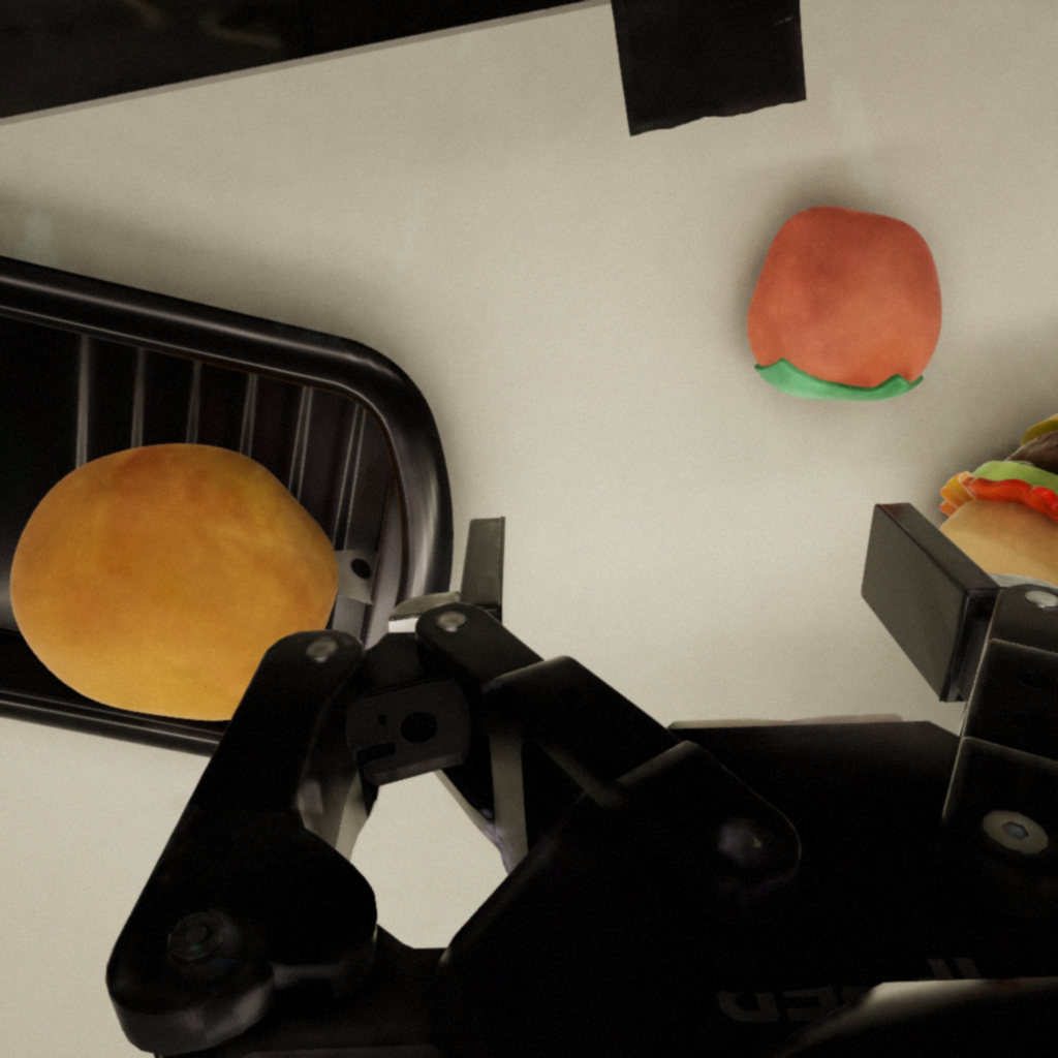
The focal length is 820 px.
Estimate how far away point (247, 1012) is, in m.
0.072
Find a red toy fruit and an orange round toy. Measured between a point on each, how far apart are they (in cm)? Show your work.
Red toy fruit: pixel (870, 317), depth: about 20.8 cm
Orange round toy: pixel (187, 547), depth: about 20.3 cm
Gap across the image: about 18.0 cm
Depth gap = 20.8 - 20.3 = 0.5 cm
Straight-line distance = sqrt(gap across the image^2 + depth gap^2) = sqrt(18.0^2 + 0.5^2) = 18.0 cm
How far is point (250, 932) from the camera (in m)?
0.074
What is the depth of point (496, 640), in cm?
11.8
